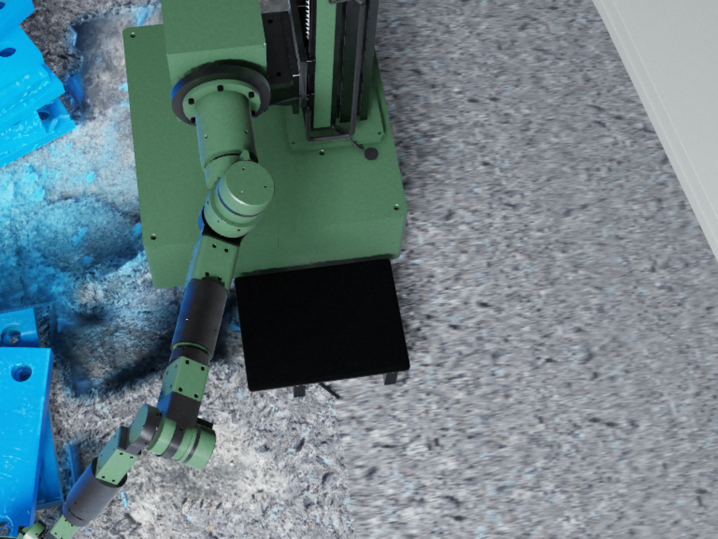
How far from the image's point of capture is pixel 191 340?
1844 mm

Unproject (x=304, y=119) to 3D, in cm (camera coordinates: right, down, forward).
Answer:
(-10.7, -29.2, 236.8)

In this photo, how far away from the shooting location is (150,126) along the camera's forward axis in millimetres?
2408

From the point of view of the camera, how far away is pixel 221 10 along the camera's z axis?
6.578 feet

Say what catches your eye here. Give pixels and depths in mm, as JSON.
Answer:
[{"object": "black rectangular slab", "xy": [306, 342], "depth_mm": 2370}, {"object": "blue slab", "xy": [50, 484], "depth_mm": 2277}]

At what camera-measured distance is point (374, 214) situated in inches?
92.41

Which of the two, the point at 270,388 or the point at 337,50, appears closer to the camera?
the point at 337,50

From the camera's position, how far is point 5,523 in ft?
7.309

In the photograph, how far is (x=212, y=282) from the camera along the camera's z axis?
6.243 feet

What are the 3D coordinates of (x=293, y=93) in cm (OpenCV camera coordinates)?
(-12.1, -32.5, 223.9)

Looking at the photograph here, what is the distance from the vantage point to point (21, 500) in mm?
2226

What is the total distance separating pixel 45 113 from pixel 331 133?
68.0 cm

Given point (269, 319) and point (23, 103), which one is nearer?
point (269, 319)

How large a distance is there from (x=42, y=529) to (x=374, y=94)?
1067 millimetres

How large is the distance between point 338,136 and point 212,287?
1.887 feet

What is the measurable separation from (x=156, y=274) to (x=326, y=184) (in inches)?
15.05

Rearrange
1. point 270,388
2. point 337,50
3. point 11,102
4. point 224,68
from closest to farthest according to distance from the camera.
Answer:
point 224,68, point 337,50, point 270,388, point 11,102

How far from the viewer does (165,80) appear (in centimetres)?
245.6
